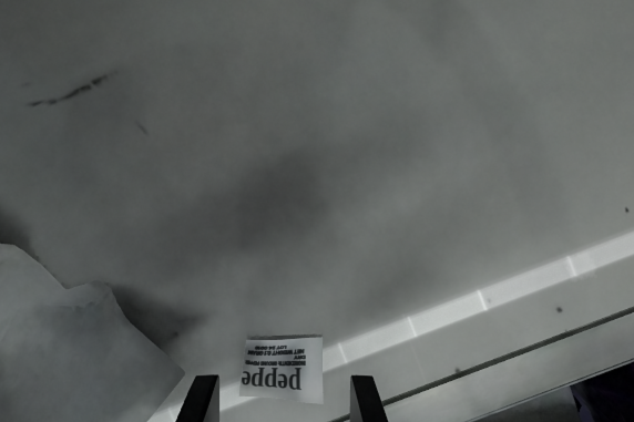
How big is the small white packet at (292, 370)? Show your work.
Actual size ≈ 2.9 cm
Edge pixels: (241, 370), (322, 370)
Size in the image = 322 − 241 = 81 px
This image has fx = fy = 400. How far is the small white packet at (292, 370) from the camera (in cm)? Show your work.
Distance = focal length × actual size ÷ size in the image = 400 × 2.9 ÷ 81 = 14.3 cm
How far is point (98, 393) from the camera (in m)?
0.127
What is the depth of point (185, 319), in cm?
14.3
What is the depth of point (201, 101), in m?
0.140
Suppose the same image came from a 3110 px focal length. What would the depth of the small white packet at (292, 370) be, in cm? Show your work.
Distance = focal length × actual size ÷ size in the image = 3110 × 2.9 ÷ 81 = 111.3 cm
